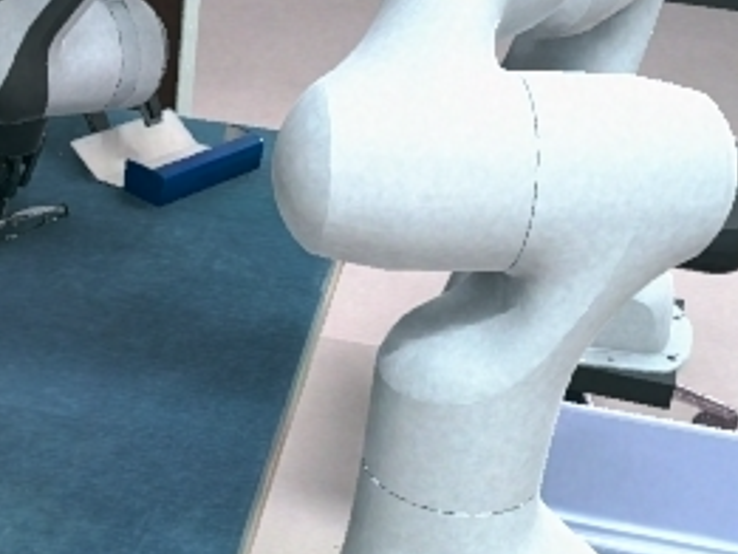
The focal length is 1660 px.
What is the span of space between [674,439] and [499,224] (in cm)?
50.2

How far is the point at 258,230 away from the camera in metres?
1.668

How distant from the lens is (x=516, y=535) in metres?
0.998

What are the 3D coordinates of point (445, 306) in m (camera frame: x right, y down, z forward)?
(0.044, 0.018, 0.987)

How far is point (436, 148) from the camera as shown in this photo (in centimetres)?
87.7

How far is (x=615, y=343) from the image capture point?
1.465 meters

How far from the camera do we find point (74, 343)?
4.654ft

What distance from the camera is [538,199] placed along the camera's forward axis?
892 mm

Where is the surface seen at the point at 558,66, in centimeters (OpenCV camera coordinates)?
(15.3, -17.1, 140.6)

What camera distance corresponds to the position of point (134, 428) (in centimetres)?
130.8

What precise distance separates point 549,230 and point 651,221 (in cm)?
5.5

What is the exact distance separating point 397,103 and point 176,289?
684 millimetres

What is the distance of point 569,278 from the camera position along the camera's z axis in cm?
92.3

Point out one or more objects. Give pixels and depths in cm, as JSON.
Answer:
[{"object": "box", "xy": [151, 173], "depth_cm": 167.7}]
